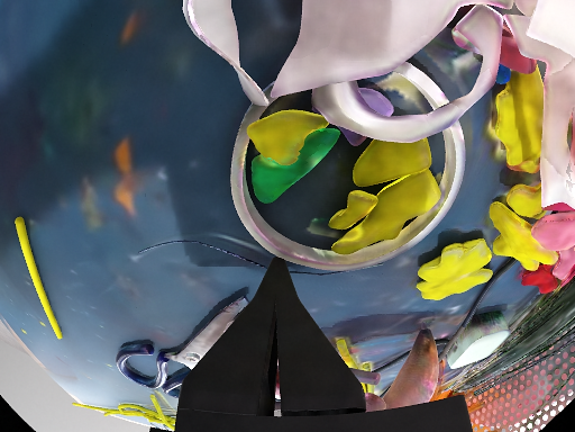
To reach the surface at column 500, row 253, the hand has to go right.
Compared with the fingertips, the surface at column 294, row 243 sits off to the side by 0.7 cm right.
The TCP must translate sideways to align with the surface at column 257, row 213, by 0.8 cm left.
